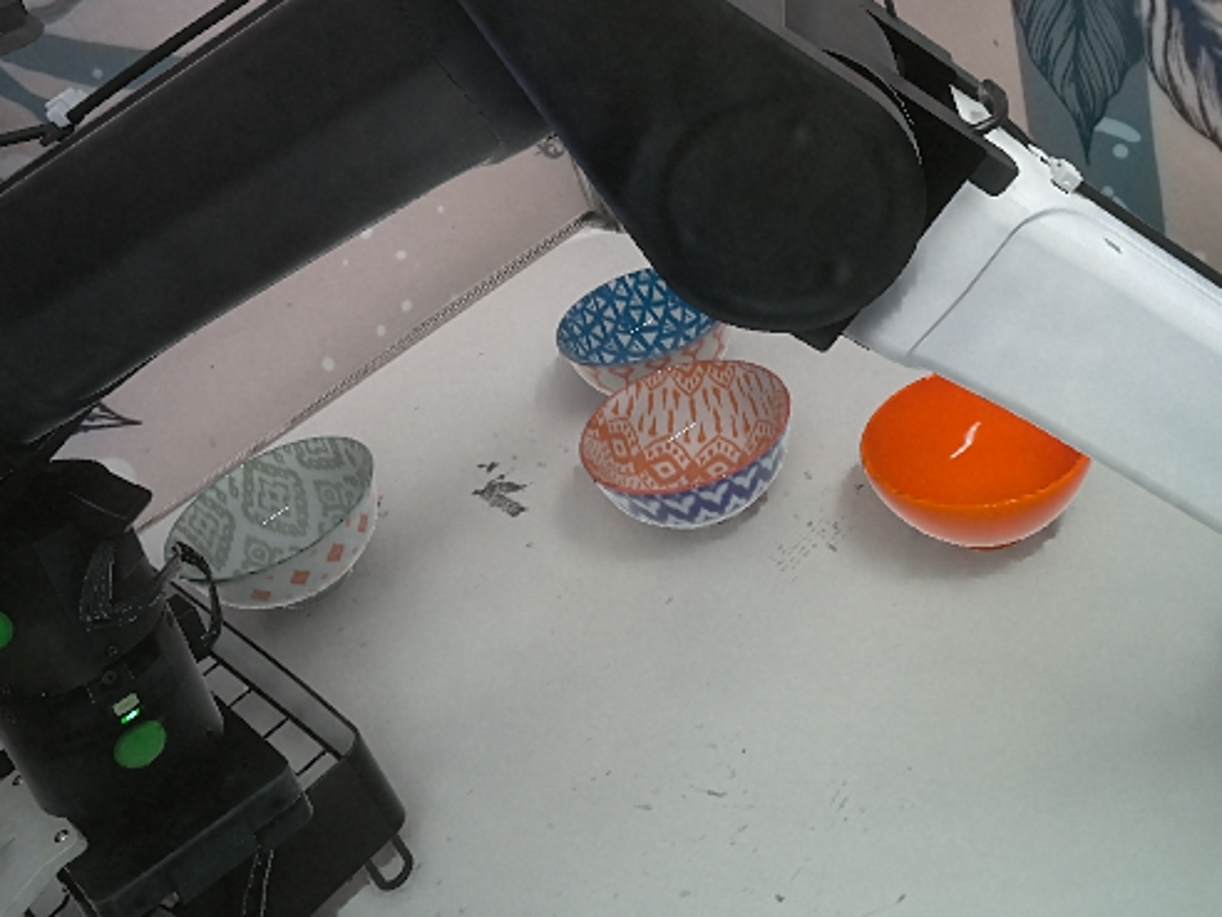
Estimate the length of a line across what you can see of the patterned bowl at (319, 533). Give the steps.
True size ~ 11.7 cm
Opposite edges: (176, 521), (375, 521)
Size in pixels = 375 - 176 = 199 px
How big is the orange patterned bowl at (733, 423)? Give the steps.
True size ~ 11.4 cm
Opposite edges: (579, 444), (787, 444)
Size in pixels = 787 - 579 = 208 px
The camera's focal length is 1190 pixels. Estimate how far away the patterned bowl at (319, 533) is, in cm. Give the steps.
Depth = focal length * true size / size in pixels = 1190 * 11.7 / 199 = 70.0 cm
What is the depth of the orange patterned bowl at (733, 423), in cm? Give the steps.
Depth = focal length * true size / size in pixels = 1190 * 11.4 / 208 = 65.2 cm
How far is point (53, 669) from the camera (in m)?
0.354
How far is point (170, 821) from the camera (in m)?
0.378
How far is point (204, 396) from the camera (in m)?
0.847
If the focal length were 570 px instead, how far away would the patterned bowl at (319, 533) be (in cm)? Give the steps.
Depth = focal length * true size / size in pixels = 570 * 11.7 / 199 = 33.5 cm
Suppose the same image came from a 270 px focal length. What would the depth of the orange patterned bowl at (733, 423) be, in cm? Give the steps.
Depth = focal length * true size / size in pixels = 270 * 11.4 / 208 = 14.8 cm
